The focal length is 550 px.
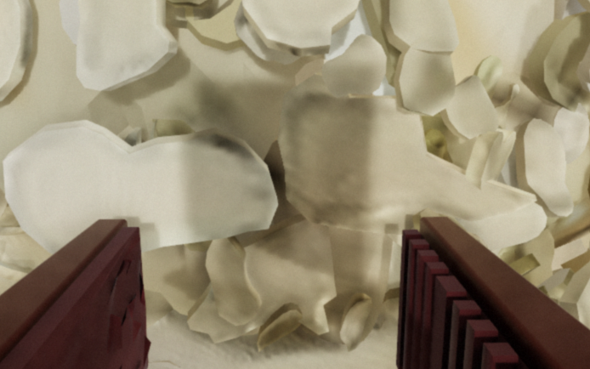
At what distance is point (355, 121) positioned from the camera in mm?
84

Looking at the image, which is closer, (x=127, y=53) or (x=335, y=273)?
(x=127, y=53)

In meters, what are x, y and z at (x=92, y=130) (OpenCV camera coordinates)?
(-0.028, -0.008, 0.077)

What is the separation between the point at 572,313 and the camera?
0.074 metres

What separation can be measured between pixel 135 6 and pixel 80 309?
4.4 centimetres

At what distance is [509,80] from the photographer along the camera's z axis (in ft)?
0.317

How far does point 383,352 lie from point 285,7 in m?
0.065

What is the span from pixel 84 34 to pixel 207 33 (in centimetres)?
1.7

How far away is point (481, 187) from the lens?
0.270 ft

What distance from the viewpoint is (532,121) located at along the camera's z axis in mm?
93

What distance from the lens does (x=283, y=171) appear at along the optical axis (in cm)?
9.2

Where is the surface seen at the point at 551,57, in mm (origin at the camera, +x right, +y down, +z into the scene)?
(41, -20, 89)

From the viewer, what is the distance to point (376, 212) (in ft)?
0.289

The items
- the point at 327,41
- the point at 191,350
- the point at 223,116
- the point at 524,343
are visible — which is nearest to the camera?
the point at 524,343

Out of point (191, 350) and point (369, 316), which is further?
point (191, 350)

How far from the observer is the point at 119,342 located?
0.062 meters

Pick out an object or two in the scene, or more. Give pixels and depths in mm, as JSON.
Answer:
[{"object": "mushroom slice", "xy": [258, 268], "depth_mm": 96}]
